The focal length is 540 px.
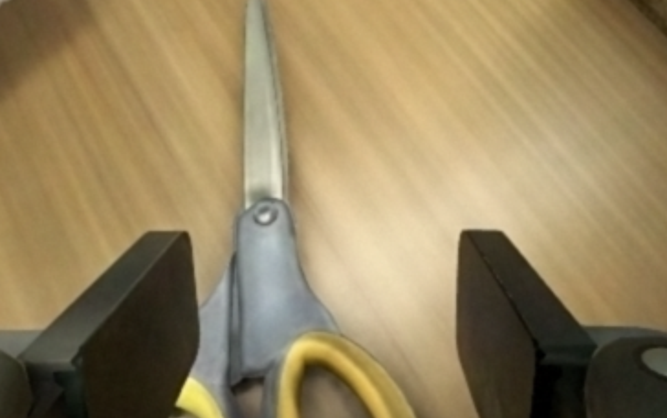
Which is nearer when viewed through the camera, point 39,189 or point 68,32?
point 39,189

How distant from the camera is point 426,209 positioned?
17.2 centimetres

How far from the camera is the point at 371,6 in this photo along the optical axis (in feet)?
0.668

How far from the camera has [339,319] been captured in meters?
0.160

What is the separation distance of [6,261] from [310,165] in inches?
3.90

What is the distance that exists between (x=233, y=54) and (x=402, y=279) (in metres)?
0.101

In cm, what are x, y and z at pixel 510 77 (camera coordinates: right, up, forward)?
(6.2, 4.5, 19.0)

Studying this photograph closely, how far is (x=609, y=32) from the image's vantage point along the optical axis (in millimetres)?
195

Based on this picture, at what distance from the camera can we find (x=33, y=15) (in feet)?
0.682

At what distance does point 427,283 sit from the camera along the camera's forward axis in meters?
0.163

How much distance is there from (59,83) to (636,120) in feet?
0.653

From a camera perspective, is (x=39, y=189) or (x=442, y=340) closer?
(x=442, y=340)

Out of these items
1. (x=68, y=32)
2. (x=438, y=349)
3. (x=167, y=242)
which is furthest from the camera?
(x=68, y=32)

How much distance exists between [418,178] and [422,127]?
19 millimetres

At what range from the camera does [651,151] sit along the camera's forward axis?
177 millimetres

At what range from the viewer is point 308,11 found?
20.4 centimetres

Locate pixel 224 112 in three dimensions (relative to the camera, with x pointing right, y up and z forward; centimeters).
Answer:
(-3.7, 3.3, 18.9)
